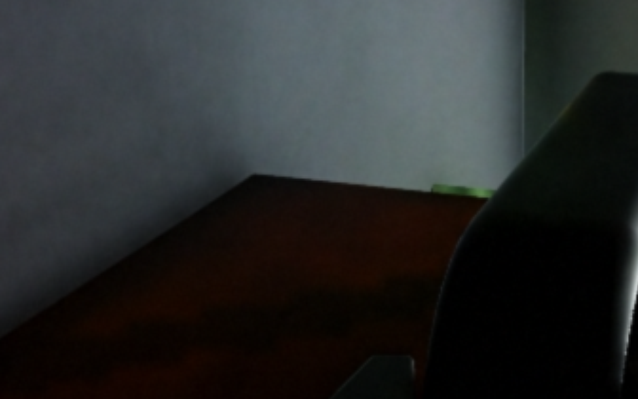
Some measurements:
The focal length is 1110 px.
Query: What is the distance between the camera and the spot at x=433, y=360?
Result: Judging by eye, the spot at x=433, y=360 is 102mm from the camera.
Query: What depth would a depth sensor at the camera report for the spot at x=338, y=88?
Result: From the viewpoint of this photo, the spot at x=338, y=88 is 284mm away.
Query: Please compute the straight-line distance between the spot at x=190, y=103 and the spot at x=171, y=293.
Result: The estimated distance from the spot at x=171, y=293 to the spot at x=190, y=103 is 49mm.
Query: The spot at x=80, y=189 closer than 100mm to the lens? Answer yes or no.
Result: no
